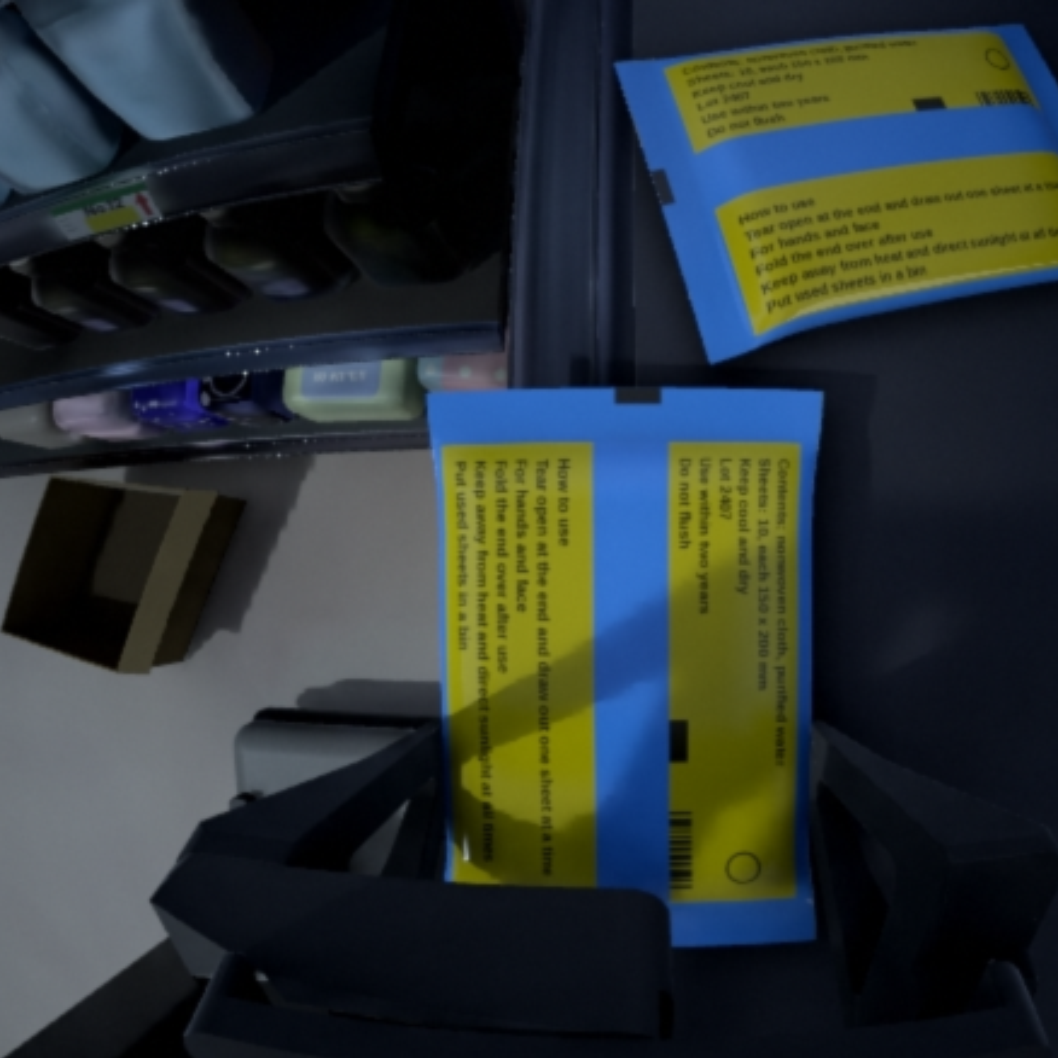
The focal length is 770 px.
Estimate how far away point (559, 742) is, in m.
0.160
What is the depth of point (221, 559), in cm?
117.9
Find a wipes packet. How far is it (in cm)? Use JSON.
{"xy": [576, 530], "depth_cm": 16.1}
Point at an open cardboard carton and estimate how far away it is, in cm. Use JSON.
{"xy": [85, 593], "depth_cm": 118.7}
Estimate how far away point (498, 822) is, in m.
0.160
